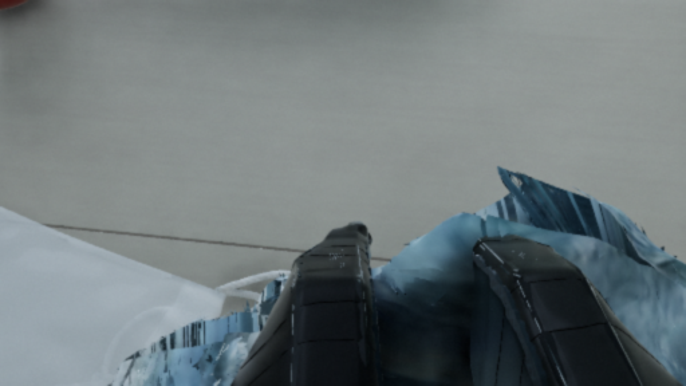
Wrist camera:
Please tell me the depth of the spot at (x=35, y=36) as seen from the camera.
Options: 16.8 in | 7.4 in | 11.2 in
16.8 in
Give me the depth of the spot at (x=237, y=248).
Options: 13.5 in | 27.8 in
13.5 in
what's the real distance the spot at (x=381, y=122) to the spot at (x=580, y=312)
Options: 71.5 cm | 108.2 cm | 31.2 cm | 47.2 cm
31.2 cm
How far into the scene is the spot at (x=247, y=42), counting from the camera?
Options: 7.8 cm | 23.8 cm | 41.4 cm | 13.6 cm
41.4 cm
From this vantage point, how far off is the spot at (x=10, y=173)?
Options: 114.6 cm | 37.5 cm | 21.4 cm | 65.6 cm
37.5 cm
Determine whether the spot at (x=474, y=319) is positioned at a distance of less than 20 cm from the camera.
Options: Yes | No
Yes
